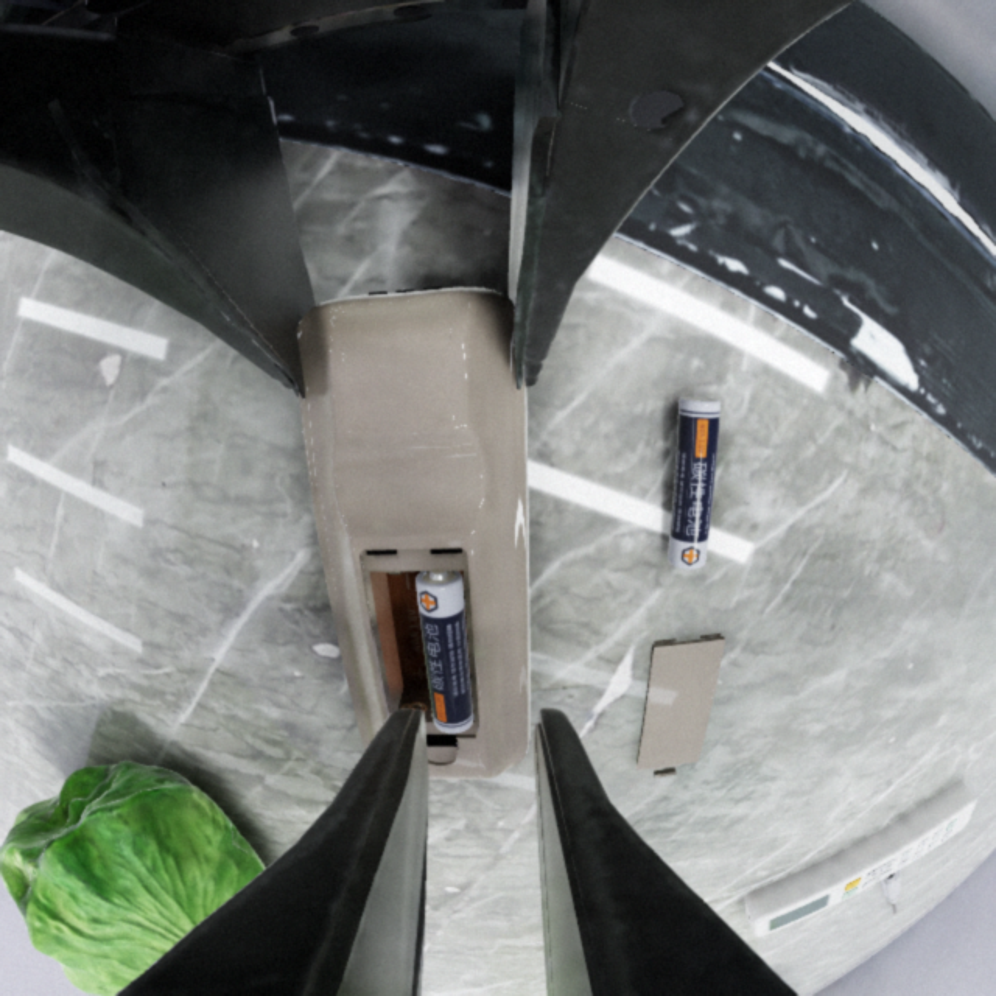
From the fingertips, the distance to the dark battery seen at 450,682 comes to 3.2 cm.
In image space, the end effector points at the point at 533,357 after moving up.
To reach the point at 752,447, the hand has to go right.
The straight-line distance between the gripper tips and the point at 691,838 is 15.7 cm.
To point right at the point at 752,447, the image-frame shift for the gripper is up.
